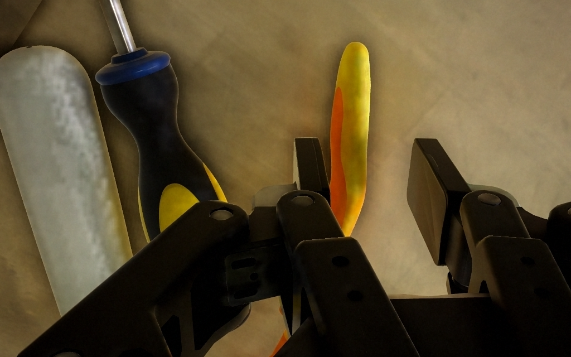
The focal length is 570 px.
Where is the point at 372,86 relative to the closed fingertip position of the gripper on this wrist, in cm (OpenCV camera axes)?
(0.5, -2.6, 0.9)

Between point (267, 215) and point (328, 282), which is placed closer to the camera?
point (328, 282)

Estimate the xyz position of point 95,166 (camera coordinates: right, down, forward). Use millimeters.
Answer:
(-58, -4, 175)

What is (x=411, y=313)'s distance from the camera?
0.323 ft

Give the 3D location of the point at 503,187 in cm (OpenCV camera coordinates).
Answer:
(7.8, 0.3, 20.3)

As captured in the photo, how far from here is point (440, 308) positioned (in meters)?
0.100

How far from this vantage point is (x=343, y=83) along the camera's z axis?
168 mm

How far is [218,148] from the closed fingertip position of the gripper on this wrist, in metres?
0.049

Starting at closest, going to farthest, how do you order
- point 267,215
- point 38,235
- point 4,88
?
point 267,215 → point 4,88 → point 38,235

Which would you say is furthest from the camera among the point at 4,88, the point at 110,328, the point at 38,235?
the point at 38,235

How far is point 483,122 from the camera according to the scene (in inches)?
7.54

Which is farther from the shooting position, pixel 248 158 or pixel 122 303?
pixel 248 158

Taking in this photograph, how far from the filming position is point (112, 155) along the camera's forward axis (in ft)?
0.624

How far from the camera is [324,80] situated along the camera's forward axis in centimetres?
18.3

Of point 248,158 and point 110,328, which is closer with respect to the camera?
point 110,328

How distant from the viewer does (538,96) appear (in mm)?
188

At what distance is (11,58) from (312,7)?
0.088 metres

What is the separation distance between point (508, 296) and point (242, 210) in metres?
0.057

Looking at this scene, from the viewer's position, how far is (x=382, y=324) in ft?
0.280

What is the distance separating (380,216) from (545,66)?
0.242ft

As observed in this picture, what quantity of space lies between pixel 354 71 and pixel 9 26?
0.103 meters

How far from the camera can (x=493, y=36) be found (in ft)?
0.588

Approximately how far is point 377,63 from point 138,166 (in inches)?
3.40

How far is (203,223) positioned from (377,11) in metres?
0.094

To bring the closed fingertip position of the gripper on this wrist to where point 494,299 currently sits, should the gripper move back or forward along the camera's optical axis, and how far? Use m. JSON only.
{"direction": "back", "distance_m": 0.077}

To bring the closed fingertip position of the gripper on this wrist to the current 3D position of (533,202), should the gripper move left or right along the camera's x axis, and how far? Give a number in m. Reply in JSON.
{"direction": "right", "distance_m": 0.066}

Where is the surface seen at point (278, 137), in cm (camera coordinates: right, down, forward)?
(-0.2, -1.4, 19.0)
